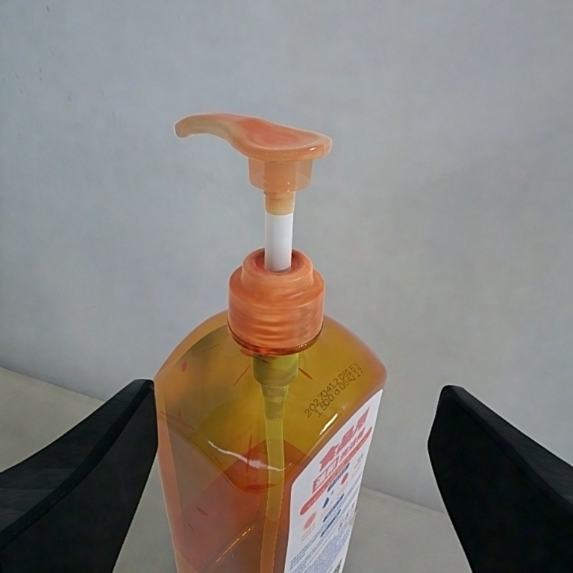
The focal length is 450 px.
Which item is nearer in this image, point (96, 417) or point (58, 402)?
point (96, 417)

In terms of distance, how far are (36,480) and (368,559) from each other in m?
0.297

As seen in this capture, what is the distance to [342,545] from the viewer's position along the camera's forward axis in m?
0.245

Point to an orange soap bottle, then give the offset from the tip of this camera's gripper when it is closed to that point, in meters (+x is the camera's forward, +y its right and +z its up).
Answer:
(281, 459), offset (0.024, -0.005, -0.022)

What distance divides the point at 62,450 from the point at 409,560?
30.2 centimetres

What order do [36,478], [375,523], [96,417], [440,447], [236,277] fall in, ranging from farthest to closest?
[375,523] > [236,277] > [440,447] > [96,417] > [36,478]

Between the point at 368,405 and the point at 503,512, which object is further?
the point at 368,405

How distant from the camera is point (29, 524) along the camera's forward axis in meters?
0.061

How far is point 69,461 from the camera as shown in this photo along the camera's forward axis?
0.266ft

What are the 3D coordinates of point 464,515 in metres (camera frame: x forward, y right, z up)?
(0.104, 0.041, -0.053)

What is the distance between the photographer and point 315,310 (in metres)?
0.155

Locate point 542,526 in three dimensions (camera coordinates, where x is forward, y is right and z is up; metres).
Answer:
(0.074, 0.042, -0.040)

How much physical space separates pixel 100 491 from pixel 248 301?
0.253ft

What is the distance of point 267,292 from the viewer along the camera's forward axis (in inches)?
5.91

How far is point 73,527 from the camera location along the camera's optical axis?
74 mm

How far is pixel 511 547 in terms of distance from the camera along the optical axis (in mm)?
84

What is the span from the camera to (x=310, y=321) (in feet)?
0.510

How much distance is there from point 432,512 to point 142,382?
0.305 m
